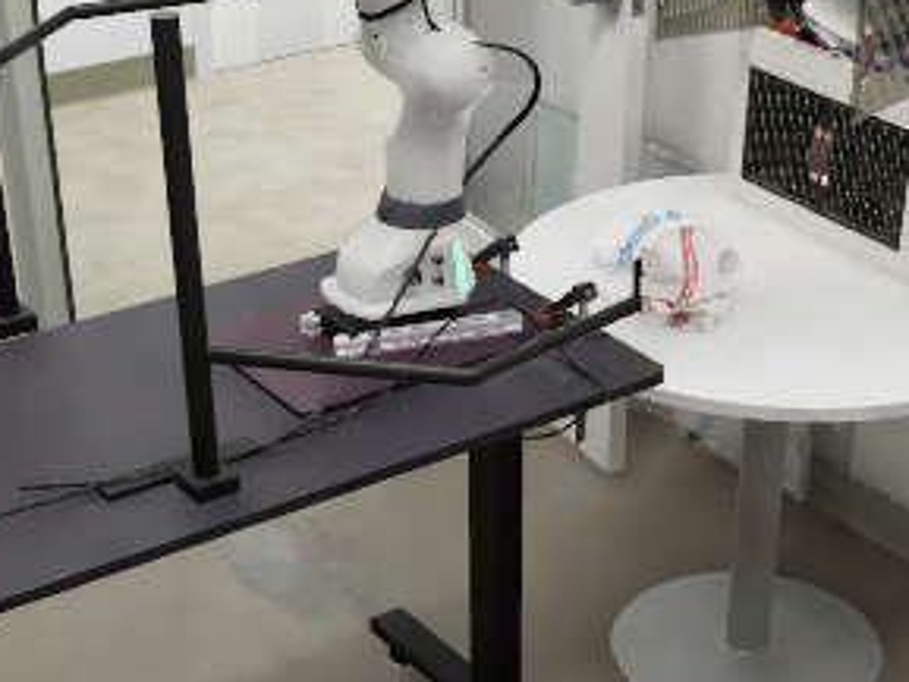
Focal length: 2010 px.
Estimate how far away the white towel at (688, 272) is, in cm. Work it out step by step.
True span: about 16.6 cm
Edge pixels: (686, 332), (691, 226)
Span in pixels = sqrt((691 - 686)^2 + (332 - 226)^2) = 106 px
Distance = focal length * true span / span in pixels = 2010 * 16.6 / 106 = 314.8 cm
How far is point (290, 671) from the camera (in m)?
3.62
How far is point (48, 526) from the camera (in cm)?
244.5
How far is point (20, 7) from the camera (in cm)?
390.9
